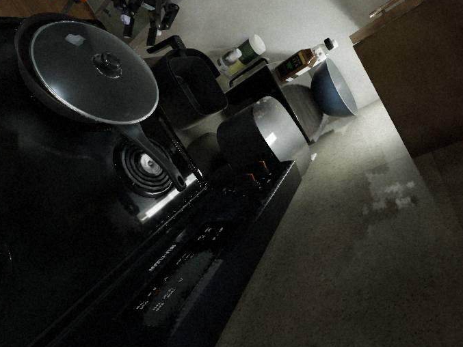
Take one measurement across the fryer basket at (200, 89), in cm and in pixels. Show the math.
Actual size ≈ 28.8 cm
Edges: (163, 40), (206, 119)
Apparent size = √((206 − 163)² + (119 − 40)²) = 90 px
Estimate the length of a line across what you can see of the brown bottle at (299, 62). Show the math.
Actual size ≈ 19.6 cm
Edges: (277, 77), (325, 45)
Apparent size = √((325 − 277)² + (77 − 45)²) = 58 px
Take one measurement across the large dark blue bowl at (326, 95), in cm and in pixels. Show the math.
Actual size ≈ 24.6 cm
Edges: (318, 67), (343, 118)
Apparent size = √((343 − 318)² + (118 − 67)²) = 57 px
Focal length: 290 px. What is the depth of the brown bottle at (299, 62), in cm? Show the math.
Distance from the camera = focal length × actual size ÷ apparent size = 290 × 19.6 ÷ 58 = 98.0 cm
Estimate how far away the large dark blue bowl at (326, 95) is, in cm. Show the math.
Distance from the camera = focal length × actual size ÷ apparent size = 290 × 24.6 ÷ 57 = 125.2 cm
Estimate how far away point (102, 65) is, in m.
0.621
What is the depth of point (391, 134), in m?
0.855
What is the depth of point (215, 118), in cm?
116.3
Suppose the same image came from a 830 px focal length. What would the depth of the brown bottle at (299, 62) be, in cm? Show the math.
Distance from the camera = focal length × actual size ÷ apparent size = 830 × 19.6 ÷ 58 = 280.5 cm
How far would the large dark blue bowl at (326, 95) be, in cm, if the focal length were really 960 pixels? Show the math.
Distance from the camera = focal length × actual size ÷ apparent size = 960 × 24.6 ÷ 57 = 414.3 cm
